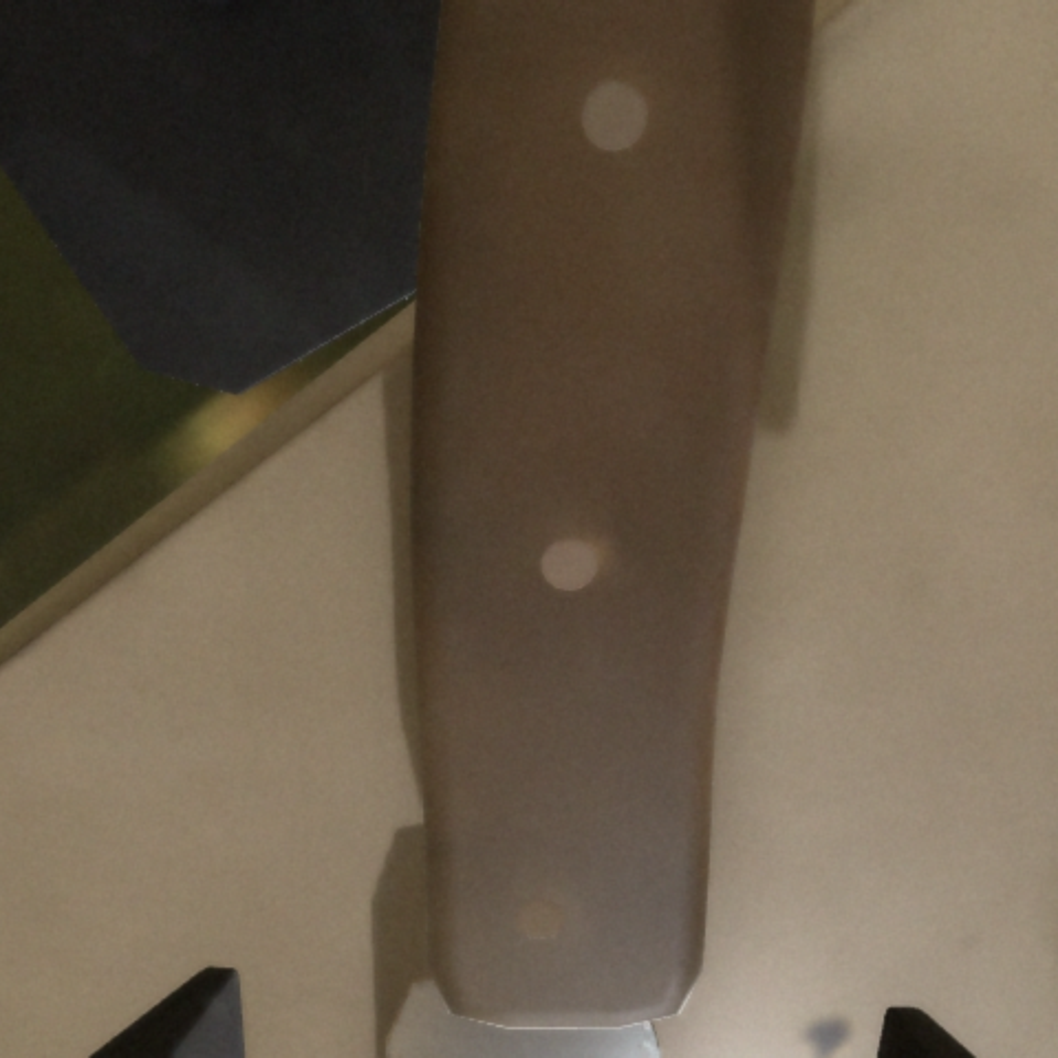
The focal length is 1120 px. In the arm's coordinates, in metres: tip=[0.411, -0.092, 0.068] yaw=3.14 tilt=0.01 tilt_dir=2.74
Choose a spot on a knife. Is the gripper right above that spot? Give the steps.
Knife: at (631, 175)
Going straight down, the gripper lands at: (560, 920)
Error right in the image ≈ 0.003 m
Error up in the image ≈ 0.075 m
Image right, in the arm's axes = (cos(yaw), sin(yaw)) = (cos(3.14), sin(3.14)) = (-1.000, 0.002)
Image up, in the arm's axes = (-sin(yaw), cos(yaw)) = (-0.002, -1.000)
Move = error right * image right + error up * image up = 0.003 * (-1.000, 0.002) + 0.075 * (-0.002, -1.000) = (-0.003, -0.075) m
New position = tip + move = (0.411, -0.092) + (-0.003, -0.075) = (0.408, -0.167) m
Length of the move = sqrt((-0.003)^2 + (-0.075)^2) = 0.075 m
Lined up (within 0.02 m)? 0.075 >= 0.02, so no
